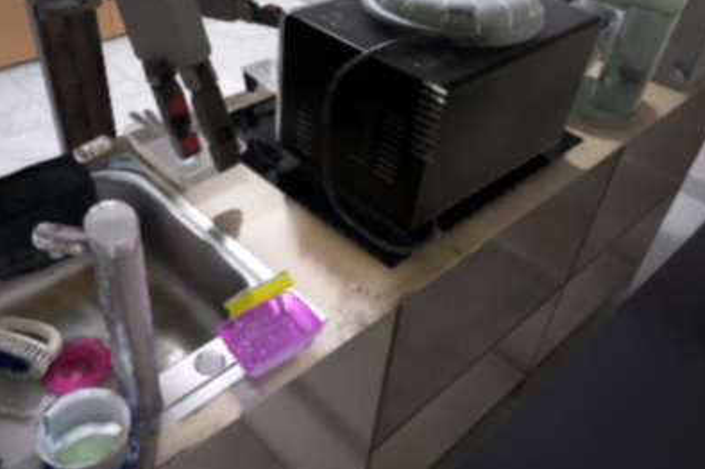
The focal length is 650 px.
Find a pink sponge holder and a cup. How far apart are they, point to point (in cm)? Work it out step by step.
Pink sponge holder: pixel (263, 324), depth ≈ 89.7 cm
Cup: pixel (84, 451), depth ≈ 72.4 cm
Difference across the image ≈ 22.0 cm
Depth difference = 89.7 - 72.4 = 17.3 cm
Straight-line distance = √(difference across the image² + depth difference²) = √(22.0² + 17.3²) = 28.0 cm
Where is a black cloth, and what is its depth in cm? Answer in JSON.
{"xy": [36, 190], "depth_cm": 110.4}
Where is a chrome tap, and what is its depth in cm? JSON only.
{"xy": [129, 362], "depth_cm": 70.4}
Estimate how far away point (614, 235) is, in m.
1.791
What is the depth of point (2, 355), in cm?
98.3
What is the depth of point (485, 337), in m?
1.485
